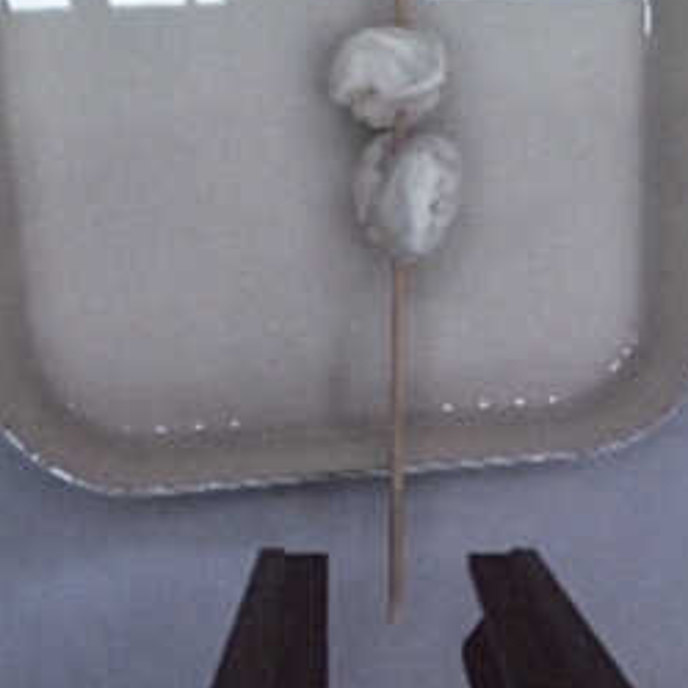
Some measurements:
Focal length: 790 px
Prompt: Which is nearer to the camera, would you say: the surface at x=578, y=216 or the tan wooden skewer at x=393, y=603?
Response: The tan wooden skewer at x=393, y=603

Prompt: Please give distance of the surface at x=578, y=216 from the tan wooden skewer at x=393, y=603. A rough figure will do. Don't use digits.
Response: Nine centimetres

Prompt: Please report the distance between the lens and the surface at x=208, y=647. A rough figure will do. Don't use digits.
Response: Seventeen centimetres

